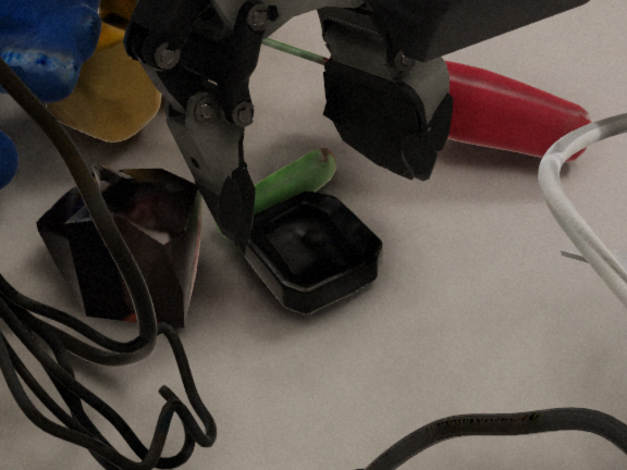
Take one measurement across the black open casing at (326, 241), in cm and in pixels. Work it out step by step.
Physical span: about 4.4 cm
Edges: (259, 276), (364, 223)
Span in pixels = sqrt((364 - 259)^2 + (276 - 223)^2) = 118 px
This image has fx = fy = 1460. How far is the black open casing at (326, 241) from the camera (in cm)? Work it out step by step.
Depth = focal length * physical span / span in pixels = 1460 * 4.4 / 118 = 54.4 cm
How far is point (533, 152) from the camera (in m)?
0.57
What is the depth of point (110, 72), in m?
0.56
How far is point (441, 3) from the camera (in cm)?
38.1
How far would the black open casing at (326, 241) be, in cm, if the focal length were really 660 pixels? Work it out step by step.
Depth = focal length * physical span / span in pixels = 660 * 4.4 / 118 = 24.6 cm
